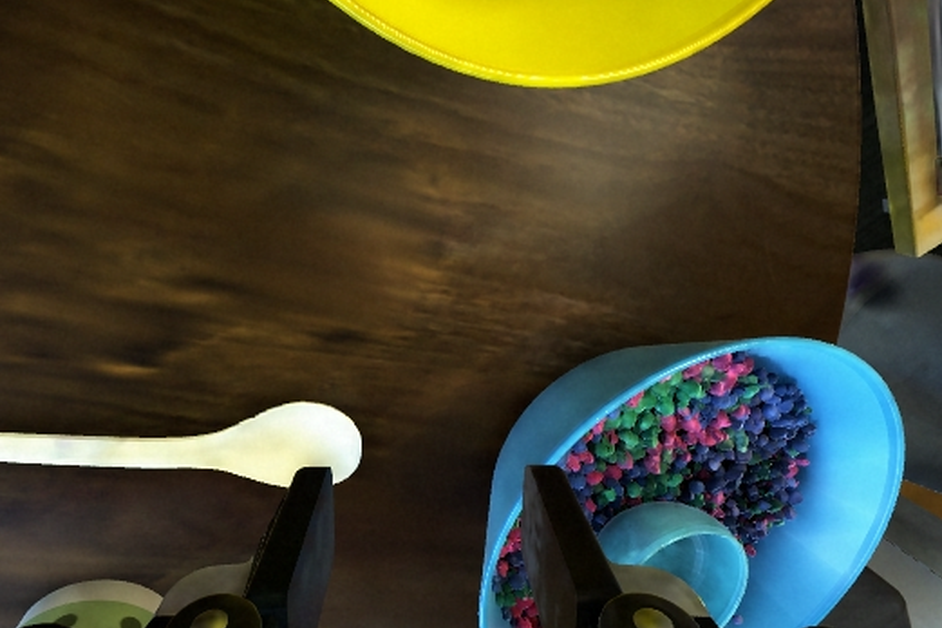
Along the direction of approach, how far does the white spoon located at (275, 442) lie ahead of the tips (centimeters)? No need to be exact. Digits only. 9
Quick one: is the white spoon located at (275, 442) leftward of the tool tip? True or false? True
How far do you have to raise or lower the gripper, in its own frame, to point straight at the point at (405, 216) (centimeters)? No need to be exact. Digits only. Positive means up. +5
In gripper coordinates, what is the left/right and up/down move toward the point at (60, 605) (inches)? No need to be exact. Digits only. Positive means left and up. (+5, -3)
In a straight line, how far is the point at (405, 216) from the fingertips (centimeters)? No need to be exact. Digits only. 11
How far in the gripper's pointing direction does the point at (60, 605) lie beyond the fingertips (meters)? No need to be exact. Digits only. 0.07
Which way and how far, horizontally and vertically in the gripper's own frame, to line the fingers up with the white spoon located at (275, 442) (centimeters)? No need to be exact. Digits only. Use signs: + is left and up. (+6, -3)
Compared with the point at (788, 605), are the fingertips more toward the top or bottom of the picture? Top
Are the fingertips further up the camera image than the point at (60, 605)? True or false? True
